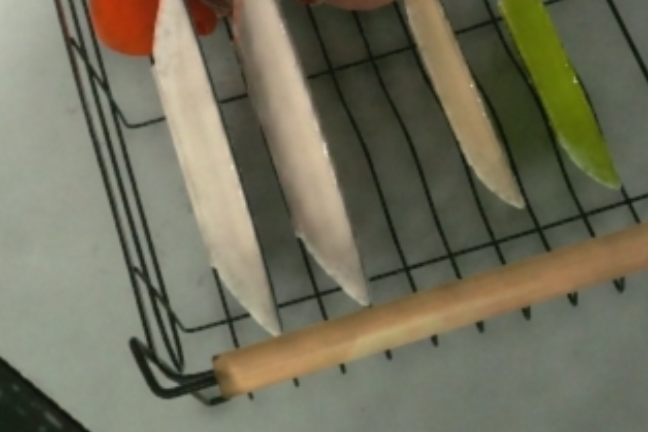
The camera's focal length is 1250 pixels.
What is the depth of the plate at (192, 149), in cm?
63.2
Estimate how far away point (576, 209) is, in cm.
73.2
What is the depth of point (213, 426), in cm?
70.8
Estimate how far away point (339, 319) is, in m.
0.524
